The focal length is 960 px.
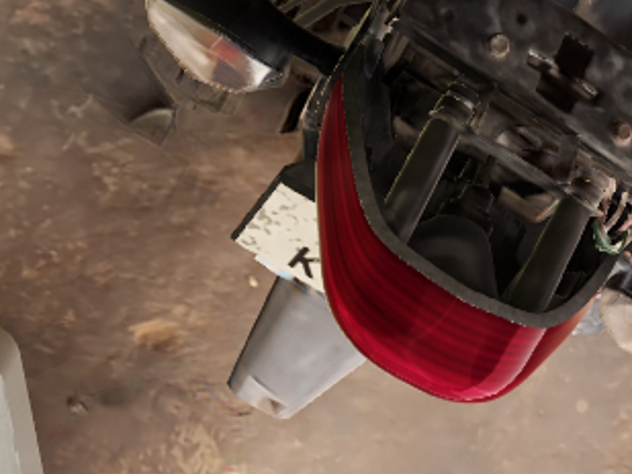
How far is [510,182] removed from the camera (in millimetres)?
637

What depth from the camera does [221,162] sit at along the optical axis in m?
1.344

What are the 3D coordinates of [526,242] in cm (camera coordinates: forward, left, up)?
(61.4, -13.5, -0.4)

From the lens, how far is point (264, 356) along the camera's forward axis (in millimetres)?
864

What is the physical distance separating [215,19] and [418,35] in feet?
0.463

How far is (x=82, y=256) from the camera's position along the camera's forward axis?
1314 mm

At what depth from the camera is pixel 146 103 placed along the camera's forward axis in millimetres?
1318

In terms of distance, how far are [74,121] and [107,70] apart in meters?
0.081

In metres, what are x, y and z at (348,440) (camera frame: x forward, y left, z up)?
(1.409, -0.049, -0.301)

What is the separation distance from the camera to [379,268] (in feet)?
1.665

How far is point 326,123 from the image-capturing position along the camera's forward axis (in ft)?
1.847

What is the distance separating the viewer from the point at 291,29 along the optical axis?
2.099 feet
